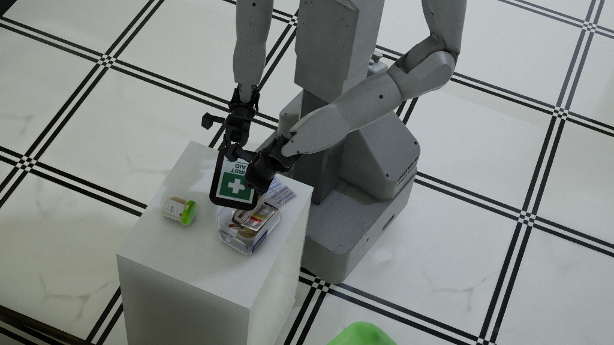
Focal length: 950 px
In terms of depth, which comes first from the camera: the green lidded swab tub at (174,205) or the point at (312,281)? The green lidded swab tub at (174,205).
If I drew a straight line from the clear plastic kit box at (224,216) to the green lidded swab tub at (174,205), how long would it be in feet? 0.5 ft.
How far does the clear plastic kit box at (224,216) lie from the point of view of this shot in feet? 8.5 ft.
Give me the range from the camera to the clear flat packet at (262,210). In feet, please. 8.6 ft.
